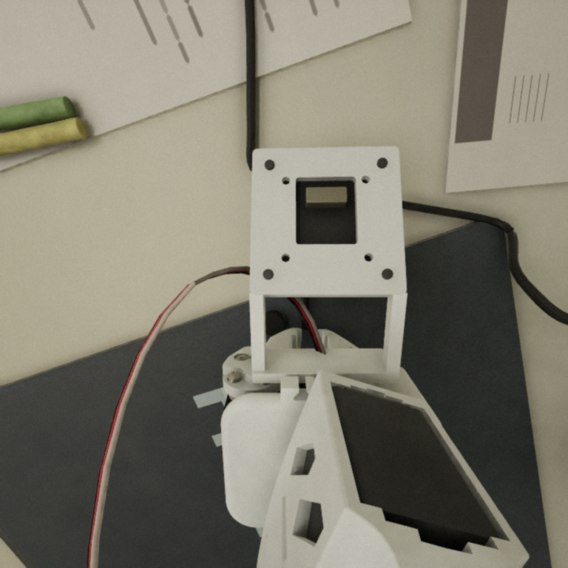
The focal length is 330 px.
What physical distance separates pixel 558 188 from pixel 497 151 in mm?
47

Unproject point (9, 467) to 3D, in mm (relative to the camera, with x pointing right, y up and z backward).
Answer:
(-190, -127, -226)

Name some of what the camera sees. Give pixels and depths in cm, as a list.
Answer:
- green stick (34, 112): 15.8 cm
- yellow stick (39, 134): 16.0 cm

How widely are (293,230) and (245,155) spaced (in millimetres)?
100

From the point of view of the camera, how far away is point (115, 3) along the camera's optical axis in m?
0.154

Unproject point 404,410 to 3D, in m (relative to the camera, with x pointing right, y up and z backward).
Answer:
(0.028, -0.030, -0.077)

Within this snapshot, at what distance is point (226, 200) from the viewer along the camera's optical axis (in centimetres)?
18.4

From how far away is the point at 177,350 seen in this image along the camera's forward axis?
0.206 metres

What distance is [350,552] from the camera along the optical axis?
4.7cm

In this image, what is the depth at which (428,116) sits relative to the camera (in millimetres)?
176

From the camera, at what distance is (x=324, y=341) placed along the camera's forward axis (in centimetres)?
17.3

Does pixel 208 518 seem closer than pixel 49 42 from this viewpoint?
No

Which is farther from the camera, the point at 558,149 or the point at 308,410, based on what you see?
the point at 558,149

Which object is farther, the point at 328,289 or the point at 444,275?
the point at 444,275

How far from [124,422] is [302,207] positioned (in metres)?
0.202

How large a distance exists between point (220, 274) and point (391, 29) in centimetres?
15.8

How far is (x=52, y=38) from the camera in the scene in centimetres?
15.7

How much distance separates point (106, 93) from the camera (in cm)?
16.4
